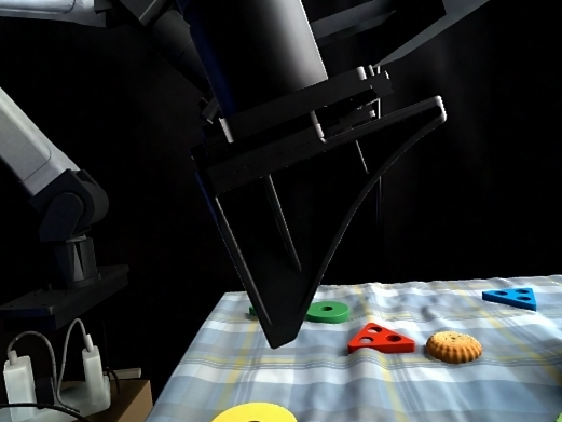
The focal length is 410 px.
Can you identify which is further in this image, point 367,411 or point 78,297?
point 78,297

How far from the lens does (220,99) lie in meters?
0.198

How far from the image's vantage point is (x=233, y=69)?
18.5 cm

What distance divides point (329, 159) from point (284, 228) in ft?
0.116

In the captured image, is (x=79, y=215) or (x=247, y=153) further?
(x=79, y=215)

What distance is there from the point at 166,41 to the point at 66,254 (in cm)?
29.3

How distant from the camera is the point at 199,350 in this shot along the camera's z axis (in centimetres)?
33.9

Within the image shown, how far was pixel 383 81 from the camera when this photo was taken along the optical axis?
182 millimetres

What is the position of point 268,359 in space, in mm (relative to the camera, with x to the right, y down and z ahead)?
(-10, 118, 316)

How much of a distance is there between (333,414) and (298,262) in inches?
4.75

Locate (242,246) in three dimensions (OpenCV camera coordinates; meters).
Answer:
(-0.016, 0.015, 0.169)

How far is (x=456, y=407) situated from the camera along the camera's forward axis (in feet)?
0.775

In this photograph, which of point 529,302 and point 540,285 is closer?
point 529,302

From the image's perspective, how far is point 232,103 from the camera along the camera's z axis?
19.1 cm

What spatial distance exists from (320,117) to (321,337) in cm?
20.7

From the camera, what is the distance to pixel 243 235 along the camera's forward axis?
0.553 feet

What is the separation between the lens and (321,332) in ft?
1.178
